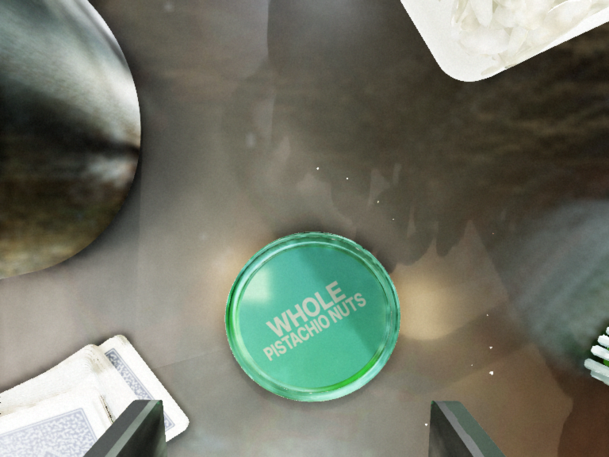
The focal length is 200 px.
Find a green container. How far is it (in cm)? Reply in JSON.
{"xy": [285, 308], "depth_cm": 9.7}
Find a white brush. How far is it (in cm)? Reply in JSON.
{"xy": [601, 372], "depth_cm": 9.7}
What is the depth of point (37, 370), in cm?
10.7
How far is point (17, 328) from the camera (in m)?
0.105
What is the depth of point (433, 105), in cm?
9.4
